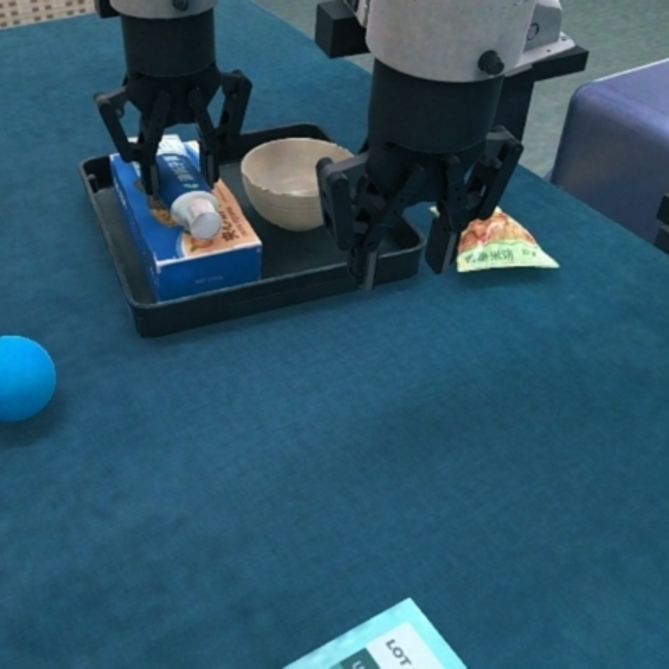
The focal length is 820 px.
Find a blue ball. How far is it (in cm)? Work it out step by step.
Location: (17, 388)
Edges: (11, 336), (11, 420)
Size in the image = 420 - 336 = 84 px
Real size: about 6.3 cm
Depth = focal length * real size / size in the image = 820 * 6.3 / 84 = 61.5 cm
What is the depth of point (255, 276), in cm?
74.5
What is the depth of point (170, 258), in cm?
70.6
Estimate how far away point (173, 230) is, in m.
0.739
